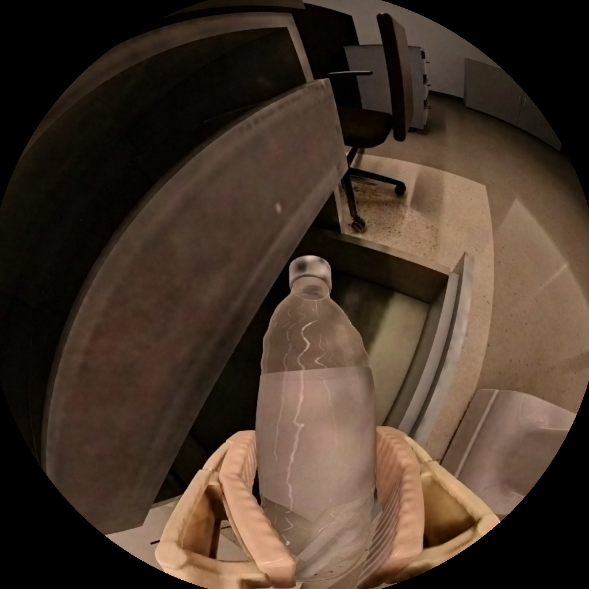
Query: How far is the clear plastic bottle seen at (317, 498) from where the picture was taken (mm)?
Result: The depth is 61 mm.
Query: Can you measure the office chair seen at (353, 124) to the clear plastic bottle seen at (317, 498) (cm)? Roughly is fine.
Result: It's about 96 cm.
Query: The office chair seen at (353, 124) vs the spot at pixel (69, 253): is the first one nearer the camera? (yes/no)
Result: no
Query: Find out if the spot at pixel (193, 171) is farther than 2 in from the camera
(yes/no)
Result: yes
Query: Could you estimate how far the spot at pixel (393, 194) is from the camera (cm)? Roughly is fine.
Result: Estimated at 103 cm.
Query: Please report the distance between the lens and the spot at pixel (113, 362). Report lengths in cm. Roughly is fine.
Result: Around 8 cm.
